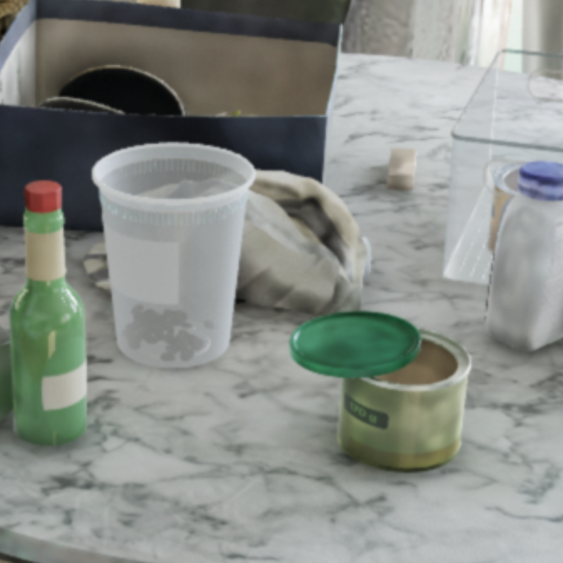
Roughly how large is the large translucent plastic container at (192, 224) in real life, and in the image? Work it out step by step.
Actual size: about 16.8 cm
Edge pixels: (173, 144), (173, 367)
Size in the image = 367 - 144 = 223 px
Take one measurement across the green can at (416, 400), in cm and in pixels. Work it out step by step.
Actual size: about 8.0 cm
Edge pixels: (341, 391), (464, 407)
Size in the image = sqrt((464 - 341)^2 + (407 - 391)^2) = 124 px
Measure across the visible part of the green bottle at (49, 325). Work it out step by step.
Actual size: about 4.8 cm
Edge pixels: (10, 327), (84, 325)
Size in the image = sqrt((84 - 10)^2 + (327 - 325)^2) = 74 px
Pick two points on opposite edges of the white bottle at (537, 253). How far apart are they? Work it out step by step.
Actual size: about 11.6 cm
Edge pixels: (524, 350), (545, 200)
Size in the image = sqrt((545 - 524)^2 + (350 - 200)^2) = 151 px
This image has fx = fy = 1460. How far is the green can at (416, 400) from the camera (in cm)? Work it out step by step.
Depth = focal length * actual size / size in the image = 1460 * 8.0 / 124 = 94.2 cm
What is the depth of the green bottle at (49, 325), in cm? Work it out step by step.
Depth = focal length * actual size / size in the image = 1460 * 4.8 / 74 = 94.7 cm
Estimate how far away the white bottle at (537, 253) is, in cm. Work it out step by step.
Depth = focal length * actual size / size in the image = 1460 * 11.6 / 151 = 112.2 cm
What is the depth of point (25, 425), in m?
0.962
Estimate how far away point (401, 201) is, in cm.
135.0
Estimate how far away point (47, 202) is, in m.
0.898
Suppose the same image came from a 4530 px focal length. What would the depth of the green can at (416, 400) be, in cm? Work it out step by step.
Depth = focal length * actual size / size in the image = 4530 * 8.0 / 124 = 292.3 cm
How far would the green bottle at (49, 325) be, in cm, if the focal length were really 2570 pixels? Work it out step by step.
Depth = focal length * actual size / size in the image = 2570 * 4.8 / 74 = 166.7 cm
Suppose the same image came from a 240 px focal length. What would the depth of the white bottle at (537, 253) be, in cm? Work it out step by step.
Depth = focal length * actual size / size in the image = 240 * 11.6 / 151 = 18.4 cm
